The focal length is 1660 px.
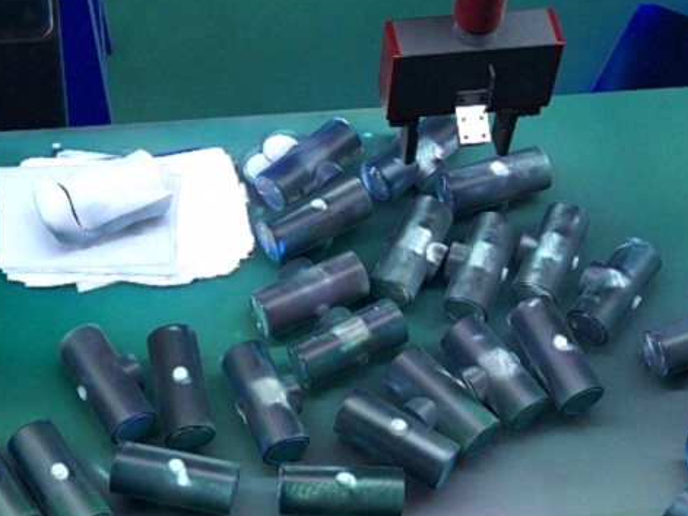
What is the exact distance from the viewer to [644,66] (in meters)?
2.278

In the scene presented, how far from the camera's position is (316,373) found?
5.070ft

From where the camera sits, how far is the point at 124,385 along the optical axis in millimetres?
1512

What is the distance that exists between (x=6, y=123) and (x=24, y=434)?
540 millimetres

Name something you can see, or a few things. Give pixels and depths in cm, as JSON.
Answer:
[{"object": "dark cylinder", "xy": [595, 307], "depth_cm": 159.9}]

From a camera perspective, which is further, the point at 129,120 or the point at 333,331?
the point at 129,120

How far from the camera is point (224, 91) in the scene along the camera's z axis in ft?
9.099

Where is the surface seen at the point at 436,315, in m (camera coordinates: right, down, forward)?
(0.091, 0.056, 1.636)

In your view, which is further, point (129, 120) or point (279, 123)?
point (129, 120)

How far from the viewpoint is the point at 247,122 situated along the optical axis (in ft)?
5.745

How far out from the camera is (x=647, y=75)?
2.269 m

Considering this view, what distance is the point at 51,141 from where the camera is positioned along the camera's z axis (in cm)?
171.6

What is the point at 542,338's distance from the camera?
61.79 inches

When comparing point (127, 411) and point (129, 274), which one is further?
point (129, 274)

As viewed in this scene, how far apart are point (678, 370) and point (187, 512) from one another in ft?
1.588

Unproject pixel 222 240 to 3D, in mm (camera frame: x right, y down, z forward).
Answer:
(-122, -18, 1660)

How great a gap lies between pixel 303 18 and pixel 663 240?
4.259ft

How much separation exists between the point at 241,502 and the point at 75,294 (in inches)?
10.77
